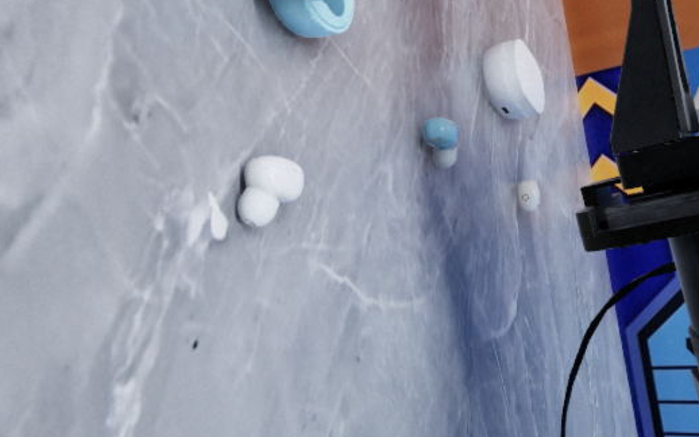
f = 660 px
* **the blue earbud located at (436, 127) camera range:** 32 cm
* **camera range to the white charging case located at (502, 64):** 41 cm
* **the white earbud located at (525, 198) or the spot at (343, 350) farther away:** the white earbud located at (525, 198)
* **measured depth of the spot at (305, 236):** 23 cm
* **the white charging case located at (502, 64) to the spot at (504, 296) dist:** 14 cm
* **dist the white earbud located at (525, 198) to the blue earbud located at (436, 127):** 14 cm
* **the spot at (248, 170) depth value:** 20 cm
